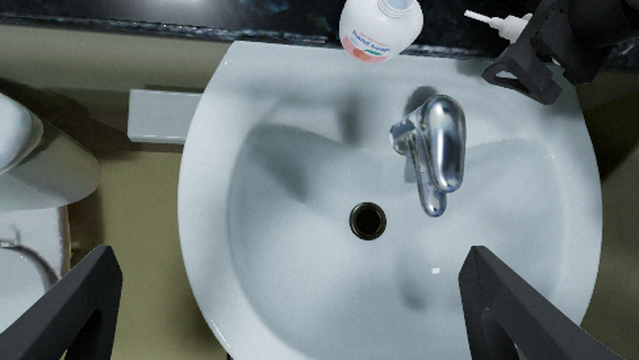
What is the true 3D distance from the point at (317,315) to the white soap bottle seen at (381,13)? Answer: Roughly 41.5 cm in a straight line.
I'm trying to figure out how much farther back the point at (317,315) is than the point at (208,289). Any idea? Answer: Roughly 11.1 cm.
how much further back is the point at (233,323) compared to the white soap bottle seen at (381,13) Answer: It's 7.8 cm farther away.
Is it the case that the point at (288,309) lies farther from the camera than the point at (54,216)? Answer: no
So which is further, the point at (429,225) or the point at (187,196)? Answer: The point at (429,225).
